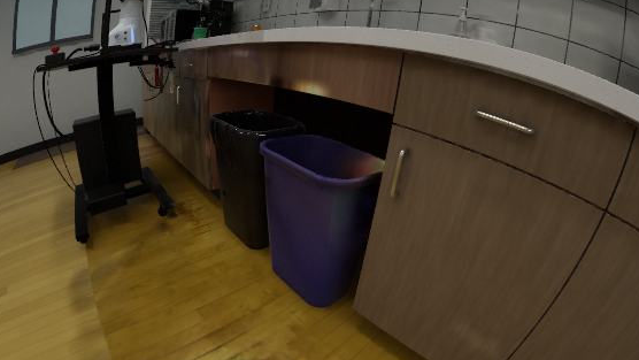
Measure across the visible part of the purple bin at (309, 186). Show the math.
True span ≈ 55.7 cm
Edges: (293, 290), (326, 137)
Apparent span = √((326 − 293)² + (290 − 137)²) = 157 px
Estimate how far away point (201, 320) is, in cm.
79.4
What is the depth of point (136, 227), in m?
1.135
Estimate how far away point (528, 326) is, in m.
0.466
